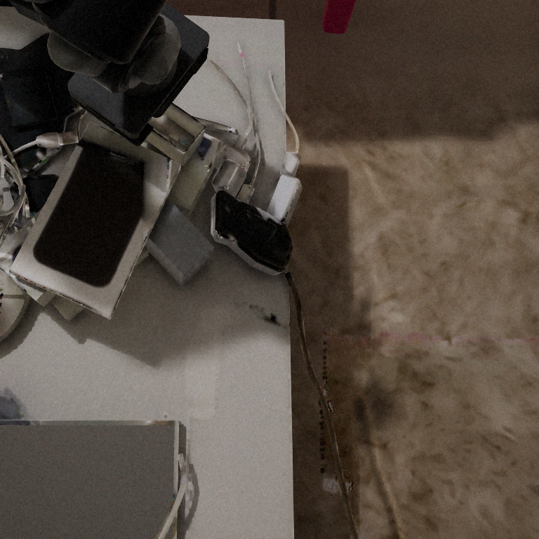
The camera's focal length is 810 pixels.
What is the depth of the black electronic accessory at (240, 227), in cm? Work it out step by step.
Real size: about 8.8 cm
Opposite edges: (210, 210), (289, 257)
Apparent size = sqrt((289 - 210)^2 + (257 - 210)^2) = 92 px
Depth = focal length * real size / apparent size = 810 * 8.8 / 92 = 77.5 cm
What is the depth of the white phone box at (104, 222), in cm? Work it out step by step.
Real size: about 9.0 cm
Opposite edges: (48, 196), (145, 241)
Apparent size = sqrt((145 - 48)^2 + (241 - 196)^2) = 107 px
Depth = focal length * real size / apparent size = 810 * 9.0 / 107 = 68.1 cm
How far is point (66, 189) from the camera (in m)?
0.689
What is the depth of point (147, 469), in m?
0.743
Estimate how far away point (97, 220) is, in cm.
68.8
